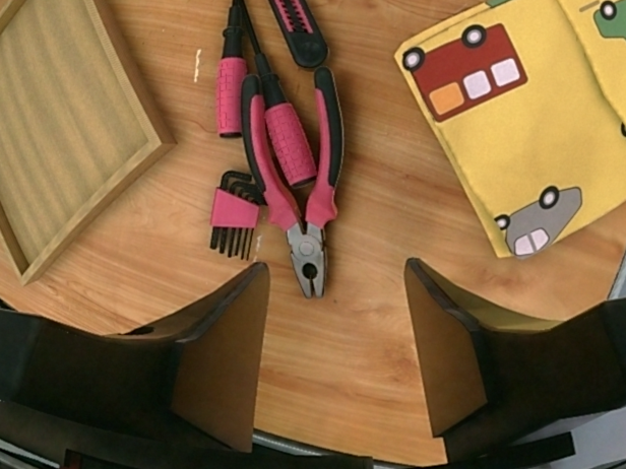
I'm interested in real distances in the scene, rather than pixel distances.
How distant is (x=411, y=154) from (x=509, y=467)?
8.43 inches

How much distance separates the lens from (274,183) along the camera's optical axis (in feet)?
0.80

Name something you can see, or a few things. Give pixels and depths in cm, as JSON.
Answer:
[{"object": "yellow folded cloth", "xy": [515, 79], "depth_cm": 21.4}, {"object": "wooden tray wall", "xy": [105, 191], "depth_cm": 25.9}]

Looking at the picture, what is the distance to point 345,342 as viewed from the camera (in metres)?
0.28

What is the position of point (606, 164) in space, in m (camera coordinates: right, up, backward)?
(0.210, 0.049, -0.206)

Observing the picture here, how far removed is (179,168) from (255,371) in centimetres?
19.4

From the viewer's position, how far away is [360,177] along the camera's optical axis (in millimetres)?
253

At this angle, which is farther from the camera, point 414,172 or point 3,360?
point 414,172

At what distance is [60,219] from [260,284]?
0.879 ft

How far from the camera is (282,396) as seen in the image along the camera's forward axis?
0.30 metres

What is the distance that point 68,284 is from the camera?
316mm

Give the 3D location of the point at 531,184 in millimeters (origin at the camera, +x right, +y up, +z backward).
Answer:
(145, 33, -215)

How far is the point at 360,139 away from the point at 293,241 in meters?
0.08

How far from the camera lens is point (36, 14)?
257mm

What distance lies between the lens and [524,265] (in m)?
0.25

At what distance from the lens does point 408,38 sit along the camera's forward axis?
8.95 inches

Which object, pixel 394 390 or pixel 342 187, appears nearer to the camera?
pixel 342 187

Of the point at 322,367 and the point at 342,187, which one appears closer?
the point at 342,187
